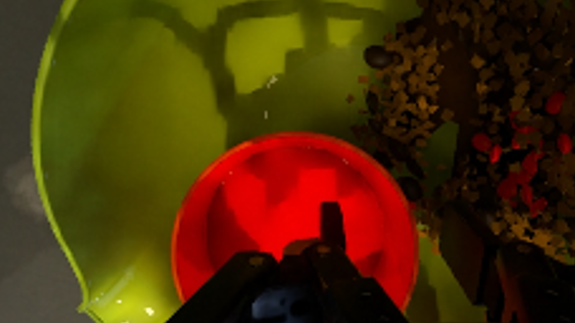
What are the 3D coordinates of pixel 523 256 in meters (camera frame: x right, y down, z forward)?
(0.063, 0.026, 0.115)

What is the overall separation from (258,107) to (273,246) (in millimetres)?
62

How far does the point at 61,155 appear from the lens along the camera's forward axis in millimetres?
138

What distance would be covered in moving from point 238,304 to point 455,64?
12.5 cm

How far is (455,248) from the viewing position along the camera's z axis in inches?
5.88

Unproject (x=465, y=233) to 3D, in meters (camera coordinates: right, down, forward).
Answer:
(0.057, 0.024, 0.140)

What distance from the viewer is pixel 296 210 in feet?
0.645

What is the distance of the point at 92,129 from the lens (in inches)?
5.99

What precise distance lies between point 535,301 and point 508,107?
8.9 centimetres

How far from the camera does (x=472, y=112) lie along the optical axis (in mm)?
178

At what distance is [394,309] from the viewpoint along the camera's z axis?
0.087 metres

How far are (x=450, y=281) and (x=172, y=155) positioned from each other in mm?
137

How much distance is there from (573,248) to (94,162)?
171mm

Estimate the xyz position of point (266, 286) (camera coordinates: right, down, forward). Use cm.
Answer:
(-0.6, 3.2, 11.0)

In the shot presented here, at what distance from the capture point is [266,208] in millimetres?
197

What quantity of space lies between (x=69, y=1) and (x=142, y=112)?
0.234 feet

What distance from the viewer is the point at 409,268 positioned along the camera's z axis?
156 millimetres

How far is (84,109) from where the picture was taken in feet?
0.474
